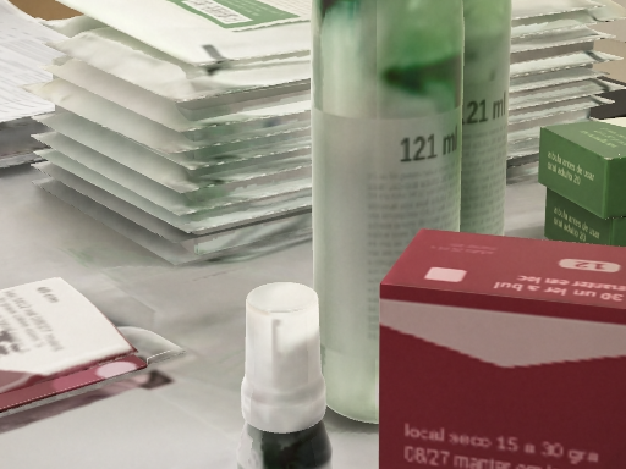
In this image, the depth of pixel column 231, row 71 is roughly 55.5 cm.
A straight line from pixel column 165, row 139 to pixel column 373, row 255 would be 17.2 cm long.
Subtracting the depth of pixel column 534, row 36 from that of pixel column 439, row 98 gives -25.2 cm.
